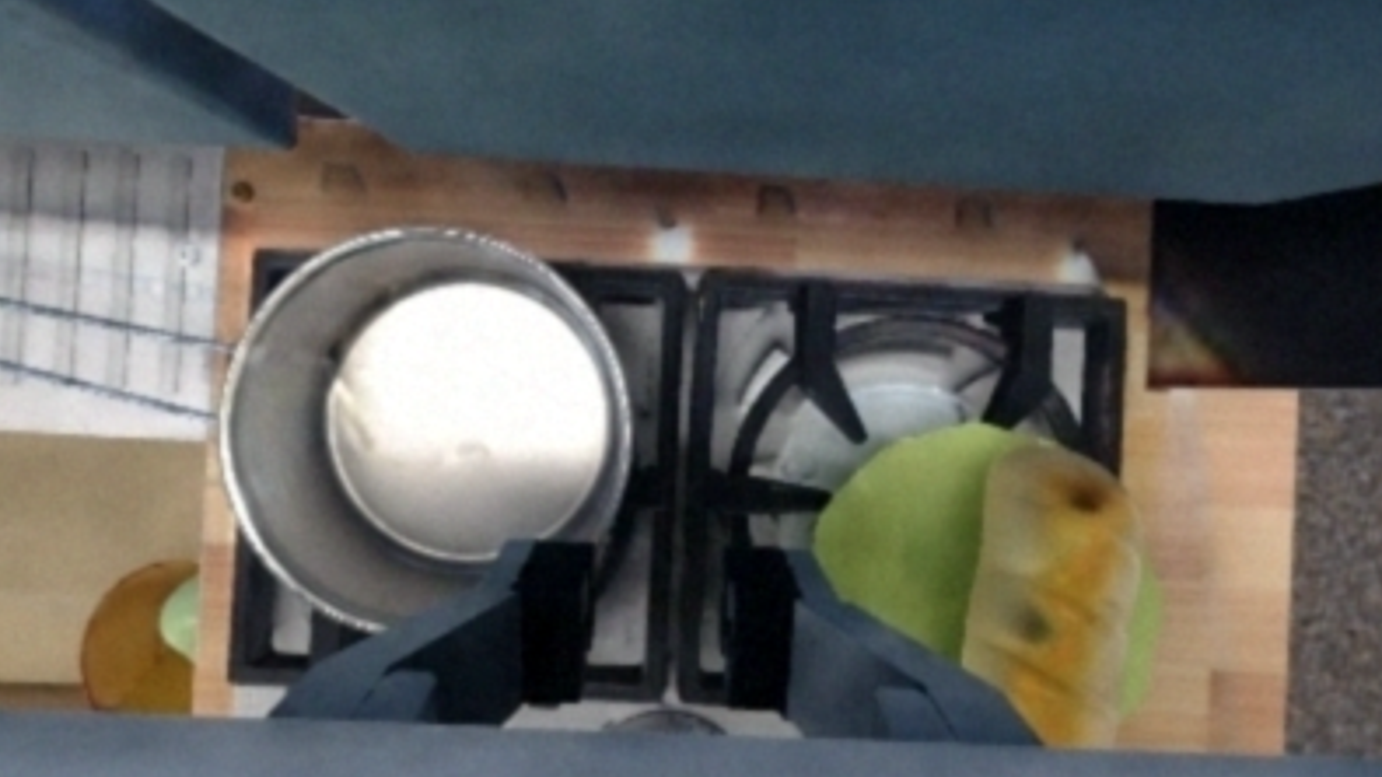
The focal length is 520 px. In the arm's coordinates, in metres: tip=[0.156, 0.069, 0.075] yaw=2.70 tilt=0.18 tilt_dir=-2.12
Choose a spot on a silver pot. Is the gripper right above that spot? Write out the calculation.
Silver pot: pixel (372, 379)
Going straight down, the gripper lands at: (656, 495)
Offset right in the picture ~ -0.083 m
Offset up in the picture ~ 0.031 m
Picture right, in the arm's axes = (cos(yaw), sin(yaw)) = (cos(2.70), sin(2.70)) = (-0.904, 0.427)
Picture up, in the arm's axes = (-sin(yaw), cos(yaw)) = (-0.427, -0.904)
Move = offset right * picture right + offset up * picture up = -0.083 * (-0.904, 0.427) + 0.031 * (-0.427, -0.904) = (0.062, -0.063) m
Goal = tip + move = (0.156, 0.069) + (0.062, -0.063) = (0.218, 0.006) m
Distance to move = sqrt(0.062**2 + (-0.063)**2) = 0.088 m
Lined up (within 0.02 m)? 0.088 >= 0.02, so no
